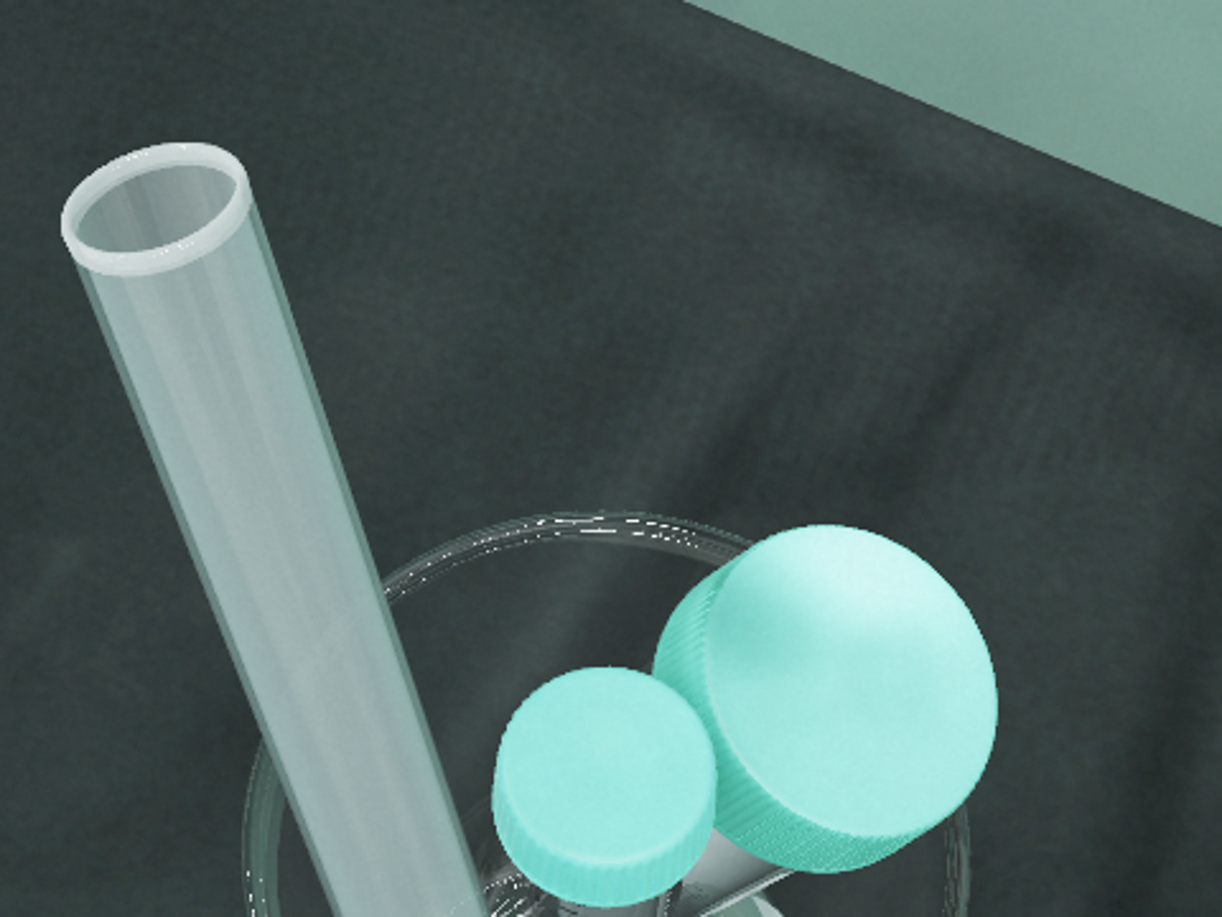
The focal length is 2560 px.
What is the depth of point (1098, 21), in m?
0.820
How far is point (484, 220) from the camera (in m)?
0.416
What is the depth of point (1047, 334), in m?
0.407
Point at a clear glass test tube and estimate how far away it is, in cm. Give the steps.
Pixel: (383, 803)
Opposite edges: (199, 571), (358, 518)
Size in pixels = √((358 - 199)² + (571 - 518)²) = 168 px
Actual size ≈ 1.6 cm
Depth = focal length · actual size / size in pixels = 2560 · 1.6 / 168 = 24.4 cm
